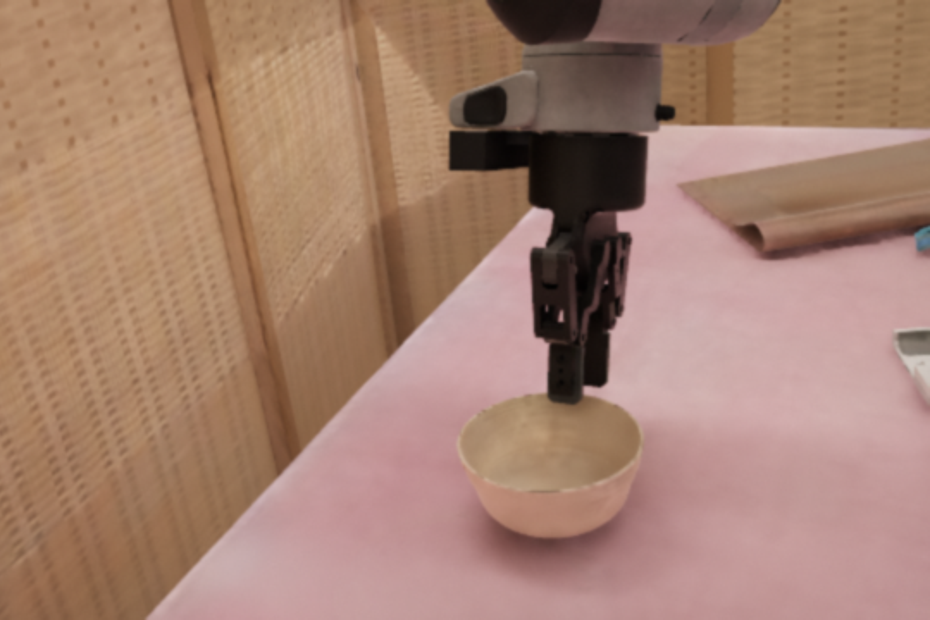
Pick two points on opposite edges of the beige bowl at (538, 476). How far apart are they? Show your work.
True size ≈ 10.5 cm
Edges: (463, 465), (638, 465)
Size in pixels = 638 − 463 = 175 px
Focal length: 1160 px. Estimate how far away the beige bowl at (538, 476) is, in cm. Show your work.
Distance = focal length × true size / size in pixels = 1160 × 10.5 / 175 = 69.6 cm
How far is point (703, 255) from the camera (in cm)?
107.7
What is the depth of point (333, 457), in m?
0.844
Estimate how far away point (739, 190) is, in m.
1.191
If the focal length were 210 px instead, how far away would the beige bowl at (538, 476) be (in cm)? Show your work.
Distance = focal length × true size / size in pixels = 210 × 10.5 / 175 = 12.6 cm
